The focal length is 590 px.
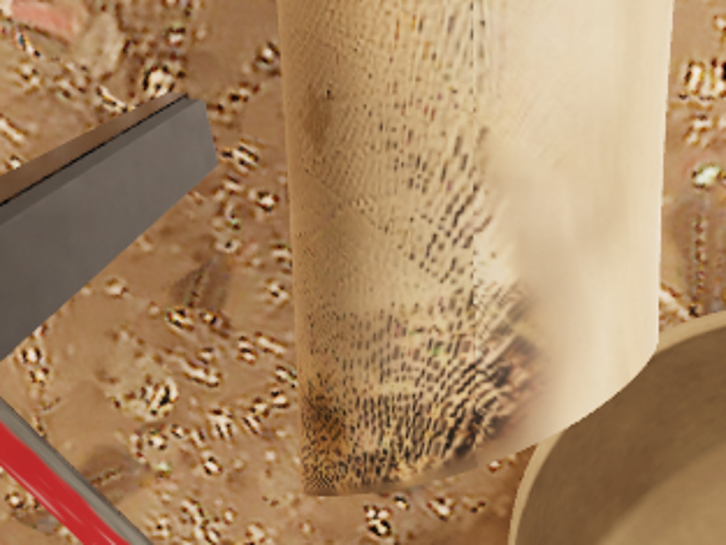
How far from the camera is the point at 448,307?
0.360 feet

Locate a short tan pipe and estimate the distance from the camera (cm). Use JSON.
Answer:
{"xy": [434, 70], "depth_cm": 10.2}

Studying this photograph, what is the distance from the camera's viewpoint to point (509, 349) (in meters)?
0.109

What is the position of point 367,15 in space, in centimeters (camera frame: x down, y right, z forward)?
(-4.6, 0.2, 10.5)

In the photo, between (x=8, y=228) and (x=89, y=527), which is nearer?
(x=8, y=228)

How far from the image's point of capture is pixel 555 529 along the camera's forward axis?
0.526 feet

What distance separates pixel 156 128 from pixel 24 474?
196 millimetres

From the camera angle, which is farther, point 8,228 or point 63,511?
point 63,511

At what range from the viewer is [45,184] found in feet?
0.242

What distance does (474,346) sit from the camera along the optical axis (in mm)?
110

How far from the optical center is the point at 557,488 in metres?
0.171

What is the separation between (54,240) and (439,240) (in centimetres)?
5.9

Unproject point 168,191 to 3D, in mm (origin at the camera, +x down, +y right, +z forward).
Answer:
(-12, -26, 93)

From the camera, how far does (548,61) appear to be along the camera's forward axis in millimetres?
99

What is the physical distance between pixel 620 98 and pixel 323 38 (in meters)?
0.057

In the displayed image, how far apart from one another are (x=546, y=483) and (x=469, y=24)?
14.3cm

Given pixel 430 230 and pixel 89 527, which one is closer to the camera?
pixel 430 230

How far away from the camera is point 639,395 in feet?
0.537
